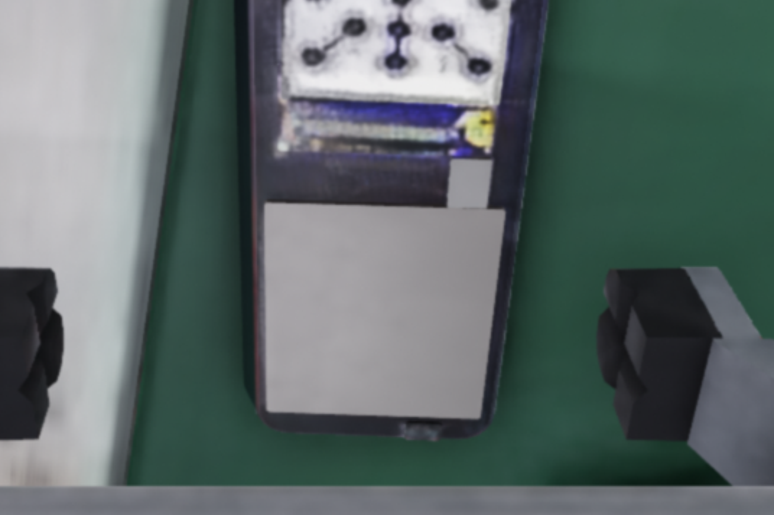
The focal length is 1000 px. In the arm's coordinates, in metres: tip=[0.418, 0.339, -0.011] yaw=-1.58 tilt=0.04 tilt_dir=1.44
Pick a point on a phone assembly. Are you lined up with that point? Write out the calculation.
Phone assembly: pixel (412, 69)
Going straight down, the gripper lands at: (333, 179)
Gap right in the image ≈ 0.013 m
Gap up in the image ≈ 0.022 m
Image right, in the arm's axes = (cos(yaw), sin(yaw)) = (cos(-1.58), sin(-1.58)) = (-0.009, -1.000)
Image up, in the arm's axes = (-sin(yaw), cos(yaw)) = (1.000, -0.009)
Move = gap right × image right + gap up × image up = 0.013 × (-0.009, -1.000) + 0.022 × (1.000, -0.009) = (0.022, -0.013) m
Goal = tip + move = (0.418, 0.339) + (0.022, -0.013) = (0.440, 0.326) m
Distance to move = √(0.022² + (-0.013)²) = 0.026 m
Lined up (within 0.02 m)? 0.026 ≥ 0.02, so no
